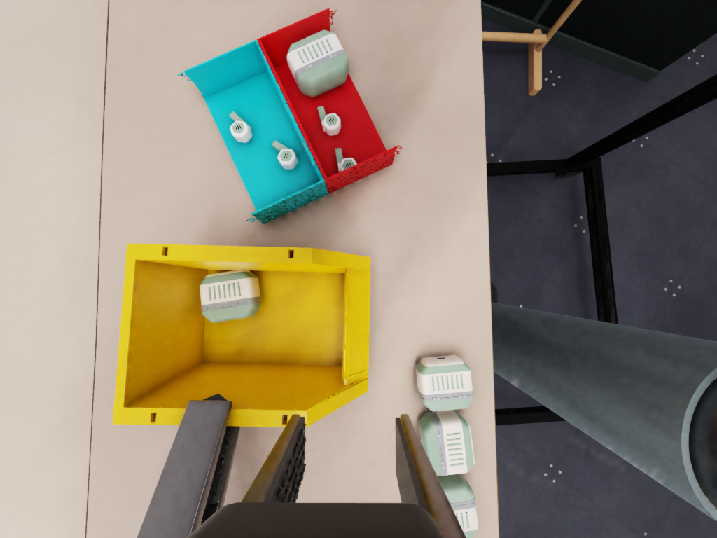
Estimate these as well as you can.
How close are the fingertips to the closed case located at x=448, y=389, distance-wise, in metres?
0.130 metres
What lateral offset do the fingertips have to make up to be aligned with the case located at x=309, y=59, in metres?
0.041 metres left
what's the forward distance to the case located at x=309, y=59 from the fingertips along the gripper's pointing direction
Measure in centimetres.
9.1 centimetres
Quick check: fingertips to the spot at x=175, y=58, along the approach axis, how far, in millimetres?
113 millimetres
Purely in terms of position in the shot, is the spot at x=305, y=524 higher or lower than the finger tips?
lower
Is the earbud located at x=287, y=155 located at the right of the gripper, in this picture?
no
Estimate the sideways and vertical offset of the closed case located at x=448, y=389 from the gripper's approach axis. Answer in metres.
0.083 metres right; 0.021 metres down
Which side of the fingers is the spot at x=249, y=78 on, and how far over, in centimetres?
10.7 centimetres left
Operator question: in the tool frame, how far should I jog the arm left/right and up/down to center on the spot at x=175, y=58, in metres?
0.184 metres left; 0.303 metres up
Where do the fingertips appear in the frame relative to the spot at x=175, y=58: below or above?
below
